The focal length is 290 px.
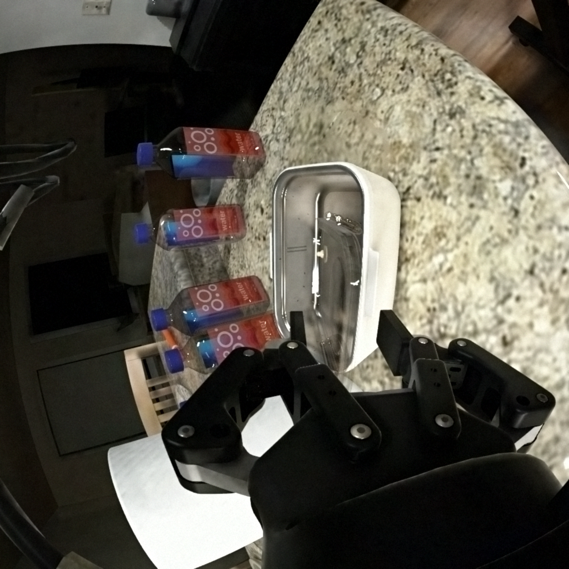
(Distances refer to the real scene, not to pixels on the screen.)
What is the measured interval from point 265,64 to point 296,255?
4.569ft

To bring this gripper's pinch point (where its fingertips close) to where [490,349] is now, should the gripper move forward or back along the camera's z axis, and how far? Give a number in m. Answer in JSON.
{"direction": "forward", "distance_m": 0.020}

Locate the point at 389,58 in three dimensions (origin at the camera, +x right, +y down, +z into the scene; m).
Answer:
(0.098, -0.211, 0.206)

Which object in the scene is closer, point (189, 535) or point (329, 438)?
point (329, 438)

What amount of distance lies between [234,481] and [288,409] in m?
0.05

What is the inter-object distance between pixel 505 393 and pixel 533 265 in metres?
0.13

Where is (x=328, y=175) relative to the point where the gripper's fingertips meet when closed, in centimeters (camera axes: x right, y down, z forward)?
(0.4, -11.7, 6.7)

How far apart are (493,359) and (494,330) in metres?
0.11

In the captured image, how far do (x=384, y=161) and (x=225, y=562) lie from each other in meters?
1.75

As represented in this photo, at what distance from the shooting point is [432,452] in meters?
0.07

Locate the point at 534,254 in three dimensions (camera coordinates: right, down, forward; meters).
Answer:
(0.175, -0.021, 0.153)

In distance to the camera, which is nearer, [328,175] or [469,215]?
[469,215]

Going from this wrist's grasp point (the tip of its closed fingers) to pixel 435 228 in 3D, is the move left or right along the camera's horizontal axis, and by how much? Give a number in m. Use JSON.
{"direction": "right", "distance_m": 0.091}

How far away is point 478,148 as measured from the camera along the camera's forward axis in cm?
17.1

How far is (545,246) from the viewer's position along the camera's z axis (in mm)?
145

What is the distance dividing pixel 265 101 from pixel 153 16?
4.144 ft

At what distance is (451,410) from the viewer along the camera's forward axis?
0.07 meters

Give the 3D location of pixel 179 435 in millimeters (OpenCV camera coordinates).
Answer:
(-30, 43, 72)

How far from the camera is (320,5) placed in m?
0.24

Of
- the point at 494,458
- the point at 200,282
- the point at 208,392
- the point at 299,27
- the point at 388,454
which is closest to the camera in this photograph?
the point at 494,458

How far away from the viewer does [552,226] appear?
0.14 meters

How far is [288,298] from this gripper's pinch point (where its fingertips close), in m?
0.16

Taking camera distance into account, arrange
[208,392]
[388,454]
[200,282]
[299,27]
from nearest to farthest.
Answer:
[388,454] → [208,392] → [200,282] → [299,27]

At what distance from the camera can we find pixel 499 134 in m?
0.15

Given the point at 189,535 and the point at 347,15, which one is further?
the point at 347,15

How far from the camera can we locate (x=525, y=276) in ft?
0.53

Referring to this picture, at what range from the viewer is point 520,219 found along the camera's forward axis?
0.516 ft
